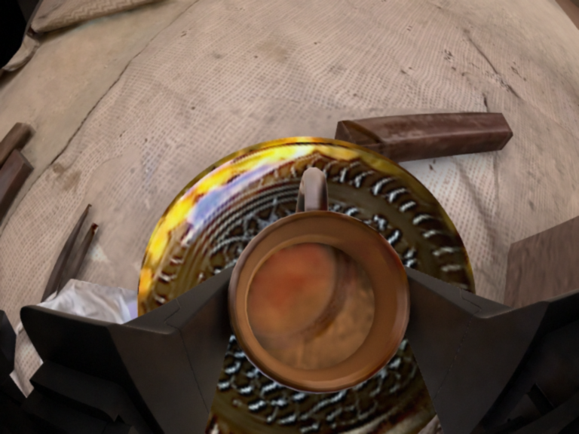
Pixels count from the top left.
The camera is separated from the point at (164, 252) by 14.9 cm.
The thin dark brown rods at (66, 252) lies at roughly 21.4 cm from the camera.
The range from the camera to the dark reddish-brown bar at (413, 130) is 21.6 cm.
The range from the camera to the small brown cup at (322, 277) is 11.6 cm.
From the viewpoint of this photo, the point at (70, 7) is 33.1 cm away.
